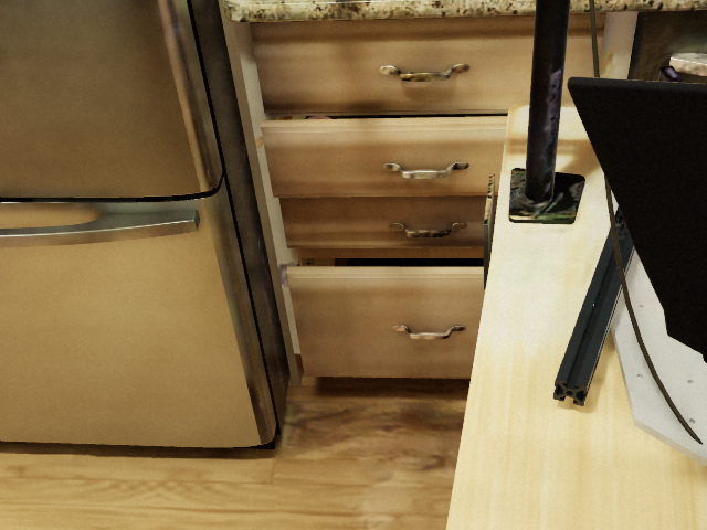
nearest to cam (the spot at pixel (360, 152)|the spot at pixel (74, 435)) = The spot at pixel (360, 152)
closer: the spot at pixel (92, 69) or the spot at pixel (438, 234) = The spot at pixel (92, 69)
camera depth of the spot at pixel (133, 263) = 142 centimetres
camera depth of the spot at pixel (510, 417) = 76 centimetres
estimated 3D distance, the spot at pixel (360, 152) to the spot at pixel (438, 234) = 22 centimetres
the spot at pixel (510, 417) to the spot at pixel (74, 435) straight line = 122 centimetres
